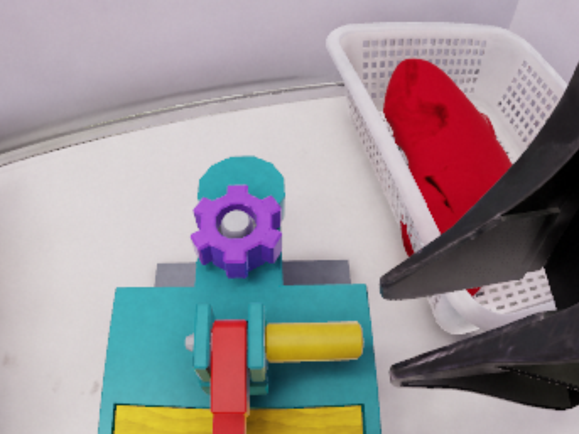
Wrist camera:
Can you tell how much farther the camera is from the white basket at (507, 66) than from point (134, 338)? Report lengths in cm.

Compared with point (134, 338), the white basket at (507, 66) is farther from the lens by 28.0cm.

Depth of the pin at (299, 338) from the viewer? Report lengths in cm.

The pin at (299, 338) is at a depth of 16.6cm.

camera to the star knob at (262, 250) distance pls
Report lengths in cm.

The star knob at (262, 250) is at a depth of 21.3cm.

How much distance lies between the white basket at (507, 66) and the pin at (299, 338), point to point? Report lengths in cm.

The Euclidean distance from the white basket at (507, 66) to the pin at (299, 338) measures 47.9cm.

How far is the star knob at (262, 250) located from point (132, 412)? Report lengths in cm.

distance from the star knob at (262, 250) to point (132, 412) is roughly 10.2cm

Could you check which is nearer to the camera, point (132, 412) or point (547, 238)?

Between point (547, 238) and point (132, 412), the nearer to the camera turns out to be point (547, 238).

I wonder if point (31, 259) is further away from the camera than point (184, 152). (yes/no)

No.

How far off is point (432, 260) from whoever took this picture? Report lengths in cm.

From the lens, point (432, 260) is about 15.4cm away.

